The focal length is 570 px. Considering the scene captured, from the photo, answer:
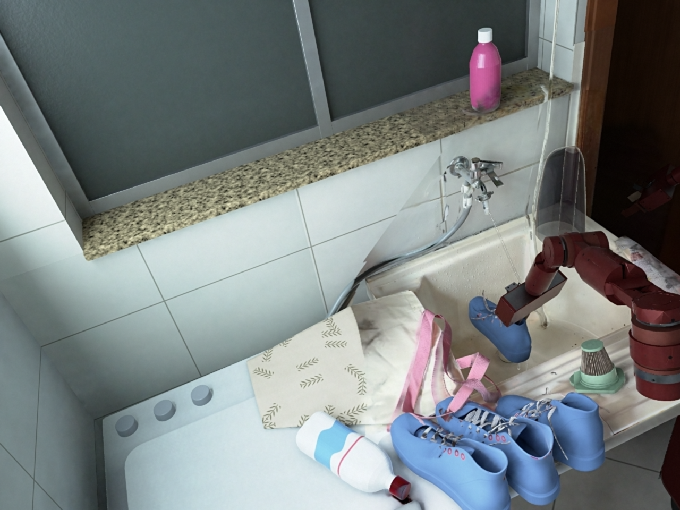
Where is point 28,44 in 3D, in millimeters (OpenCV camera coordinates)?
(-544, -367, 1003)

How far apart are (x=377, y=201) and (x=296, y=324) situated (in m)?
0.370

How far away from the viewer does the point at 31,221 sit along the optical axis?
1039mm

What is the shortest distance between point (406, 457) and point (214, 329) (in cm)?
55.5

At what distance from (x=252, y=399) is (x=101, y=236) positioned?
44.6cm

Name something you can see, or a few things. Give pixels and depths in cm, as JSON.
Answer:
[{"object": "smoky dust cup", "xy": [563, 172], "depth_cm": 126.7}, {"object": "green vacuum filter", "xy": [608, 380], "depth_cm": 110.1}, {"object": "cream tote bag", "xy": [393, 368], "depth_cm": 118.0}, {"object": "white bottle", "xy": [371, 473], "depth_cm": 96.0}]

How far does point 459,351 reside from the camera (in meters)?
1.527

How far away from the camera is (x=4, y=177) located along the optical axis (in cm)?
98.2

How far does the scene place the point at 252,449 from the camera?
109.5 centimetres

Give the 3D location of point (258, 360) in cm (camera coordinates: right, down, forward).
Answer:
(-17.9, 23.4, 126.5)

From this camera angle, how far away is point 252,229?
48.02 inches

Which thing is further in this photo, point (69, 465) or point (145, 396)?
point (145, 396)

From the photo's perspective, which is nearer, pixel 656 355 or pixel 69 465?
pixel 656 355

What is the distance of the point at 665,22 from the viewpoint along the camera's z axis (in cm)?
184.3

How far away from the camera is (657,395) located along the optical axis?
2.597ft

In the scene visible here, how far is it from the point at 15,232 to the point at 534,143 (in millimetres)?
1131

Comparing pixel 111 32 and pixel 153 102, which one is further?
pixel 153 102

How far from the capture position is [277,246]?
1267mm
